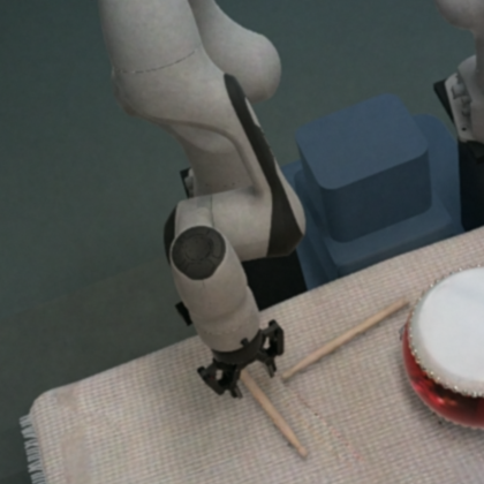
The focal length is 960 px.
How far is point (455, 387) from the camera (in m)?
1.309
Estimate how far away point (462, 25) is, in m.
1.420
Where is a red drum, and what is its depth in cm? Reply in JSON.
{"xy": [454, 350], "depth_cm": 133.0}
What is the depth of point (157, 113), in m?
1.136
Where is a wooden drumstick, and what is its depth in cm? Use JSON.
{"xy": [371, 320], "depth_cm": 152.1}
